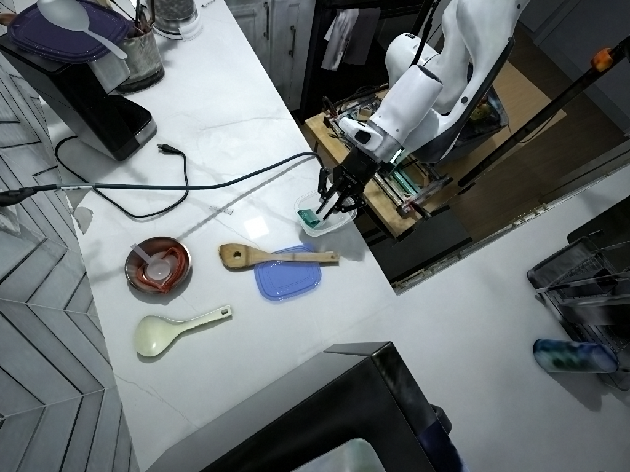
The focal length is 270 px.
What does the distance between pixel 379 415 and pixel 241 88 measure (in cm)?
93.9

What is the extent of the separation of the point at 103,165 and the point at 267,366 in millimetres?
655

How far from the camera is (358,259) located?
728mm

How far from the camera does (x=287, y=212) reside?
0.74 metres

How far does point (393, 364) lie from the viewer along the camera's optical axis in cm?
32.6

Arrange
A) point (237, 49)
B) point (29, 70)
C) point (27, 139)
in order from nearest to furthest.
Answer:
point (29, 70) → point (27, 139) → point (237, 49)

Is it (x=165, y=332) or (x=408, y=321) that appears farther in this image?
(x=408, y=321)

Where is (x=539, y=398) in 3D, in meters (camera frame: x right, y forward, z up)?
(0.558, 0.674, -0.404)

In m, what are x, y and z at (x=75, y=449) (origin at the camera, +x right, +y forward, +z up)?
(-0.335, 0.380, -0.299)

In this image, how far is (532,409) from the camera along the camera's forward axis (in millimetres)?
661

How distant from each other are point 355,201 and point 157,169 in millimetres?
1352

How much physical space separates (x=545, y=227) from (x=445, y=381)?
2.040 feet

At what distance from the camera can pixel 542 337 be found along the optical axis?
0.74 m

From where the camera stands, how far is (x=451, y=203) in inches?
79.51

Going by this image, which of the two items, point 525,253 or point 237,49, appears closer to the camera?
point 525,253

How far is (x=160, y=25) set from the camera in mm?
867

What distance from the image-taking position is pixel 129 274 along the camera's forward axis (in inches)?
23.30
